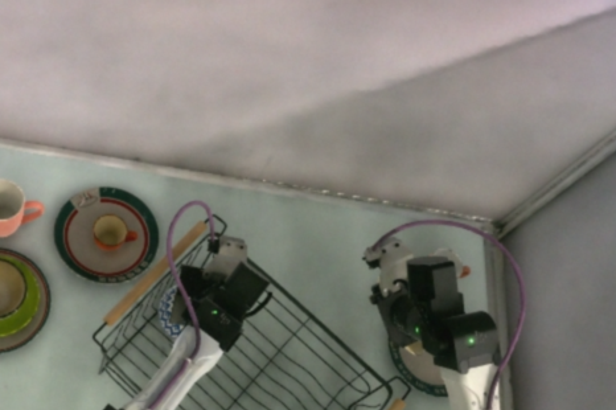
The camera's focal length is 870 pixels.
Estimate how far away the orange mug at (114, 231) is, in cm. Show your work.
Real size ≈ 6.8 cm
Edge pixels: (99, 247), (124, 222)
Apparent size = √((124 - 99)² + (247 - 222)²) = 35 px
Distance from the camera = focal length · real size / apparent size = 870 · 6.8 / 35 = 169.0 cm
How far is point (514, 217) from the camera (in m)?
1.862
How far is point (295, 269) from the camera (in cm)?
172.8
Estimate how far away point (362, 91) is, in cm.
149.7
